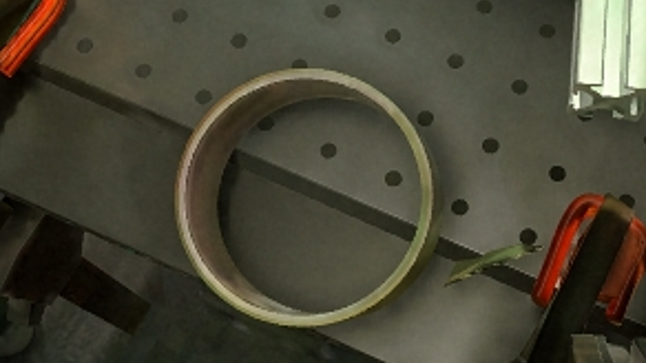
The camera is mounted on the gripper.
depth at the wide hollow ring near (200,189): 27 cm.
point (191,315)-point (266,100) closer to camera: Point (266,100).
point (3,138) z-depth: 32 cm.
